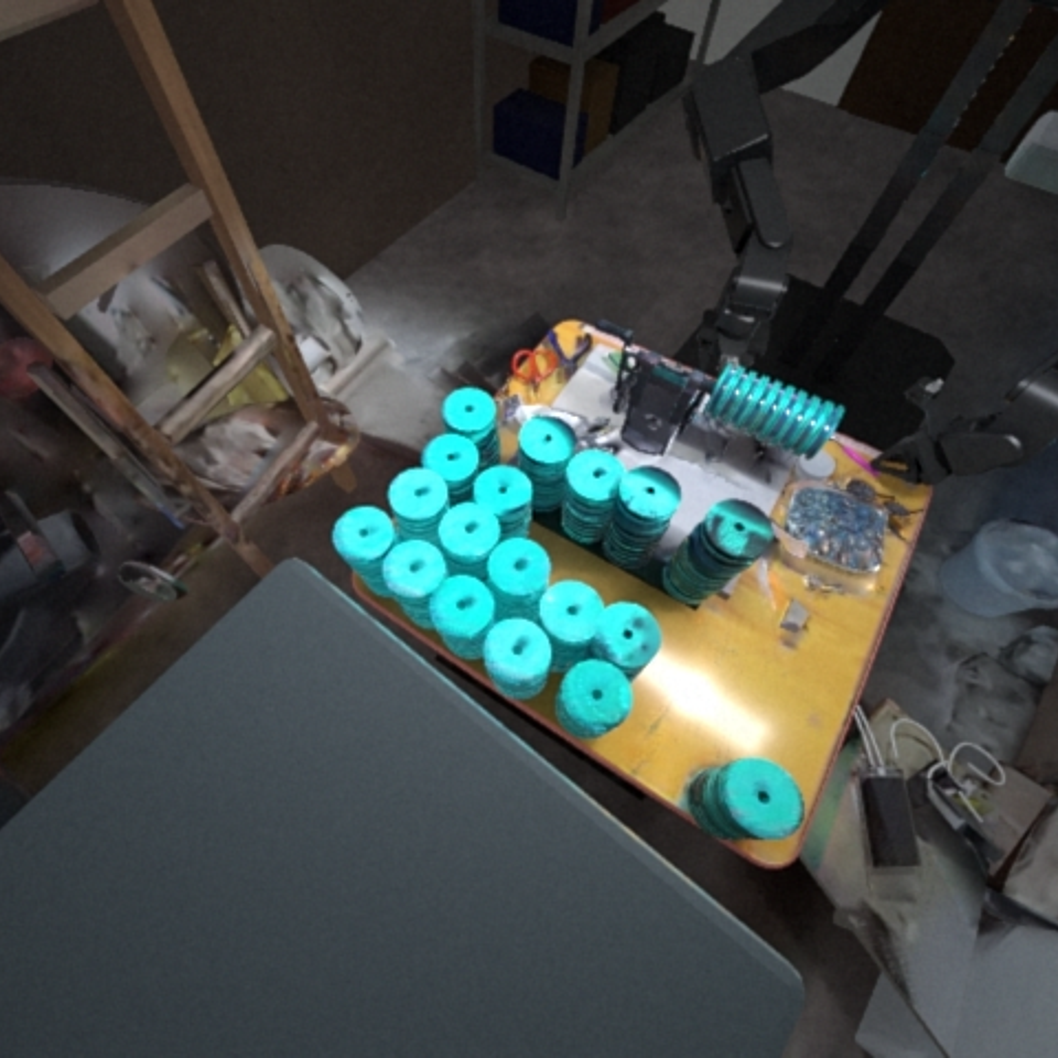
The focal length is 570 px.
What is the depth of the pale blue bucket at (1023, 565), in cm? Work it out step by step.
True size: about 22.2 cm
Opposite edges: (1006, 518), (1018, 610)
Size in the image = sqrt((1018 - 1006)^2 + (610 - 518)^2) = 93 px
Distance from the camera = focal length * true size / size in the image = 570 * 22.2 / 93 = 136.1 cm
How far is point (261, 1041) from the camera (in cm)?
33.6
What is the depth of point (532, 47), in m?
1.85
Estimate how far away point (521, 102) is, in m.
2.14
